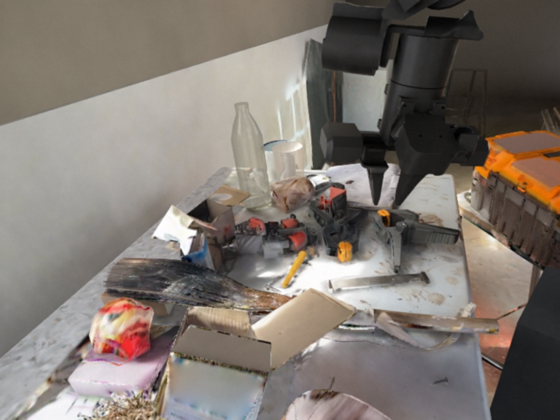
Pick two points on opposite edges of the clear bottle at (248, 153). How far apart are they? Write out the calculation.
Actual size ≈ 21.9 cm
Edge pixels: (240, 102), (258, 206)
Apparent size = √((258 − 240)² + (206 − 102)²) = 106 px
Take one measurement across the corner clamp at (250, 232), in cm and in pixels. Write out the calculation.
Actual size ≈ 6.2 cm
Edge pixels: (248, 220), (254, 253)
Apparent size = √((254 − 248)² + (253 − 220)²) = 34 px
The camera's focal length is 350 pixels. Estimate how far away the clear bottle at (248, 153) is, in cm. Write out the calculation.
Depth = focal length × actual size / apparent size = 350 × 21.9 / 106 = 72.3 cm
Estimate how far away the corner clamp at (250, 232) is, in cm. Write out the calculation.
Depth = focal length × actual size / apparent size = 350 × 6.2 / 34 = 63.8 cm
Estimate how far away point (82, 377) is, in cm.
39.8
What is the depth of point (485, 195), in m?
0.912
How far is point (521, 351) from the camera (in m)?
0.445
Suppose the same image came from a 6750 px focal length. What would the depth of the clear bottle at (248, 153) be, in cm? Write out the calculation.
Depth = focal length × actual size / apparent size = 6750 × 21.9 / 106 = 1394.6 cm
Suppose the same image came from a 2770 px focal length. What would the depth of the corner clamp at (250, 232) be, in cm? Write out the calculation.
Depth = focal length × actual size / apparent size = 2770 × 6.2 / 34 = 505.1 cm
